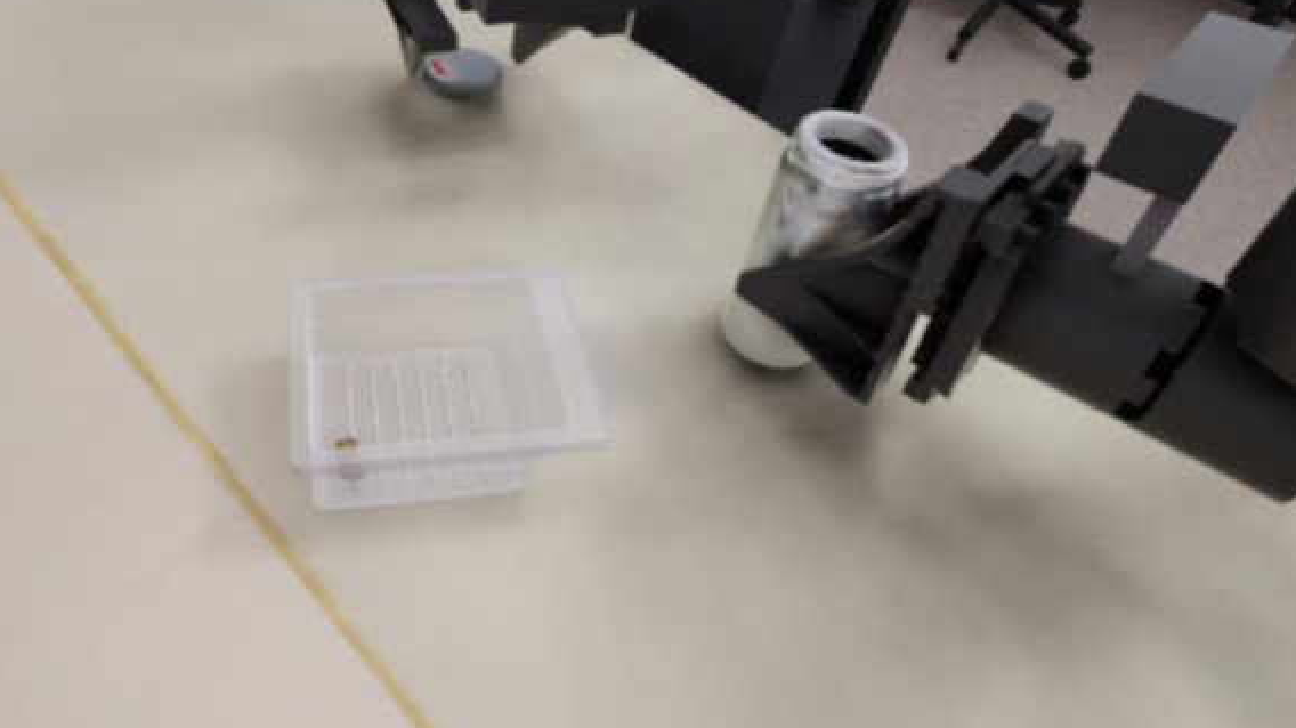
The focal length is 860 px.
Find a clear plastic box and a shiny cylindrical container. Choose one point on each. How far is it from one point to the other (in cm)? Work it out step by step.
Clear plastic box: pixel (439, 373), depth ≈ 38.8 cm
Shiny cylindrical container: pixel (827, 160), depth ≈ 33.8 cm
Gap across the image ≈ 18.0 cm
Depth gap = 38.8 − 33.8 = 5.0 cm
Distance = √(gap across the image² + depth gap²) = √(18.0² + 5.0²) = 18.7 cm
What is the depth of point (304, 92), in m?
0.533
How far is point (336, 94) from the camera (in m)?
0.535
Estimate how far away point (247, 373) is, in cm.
37.6
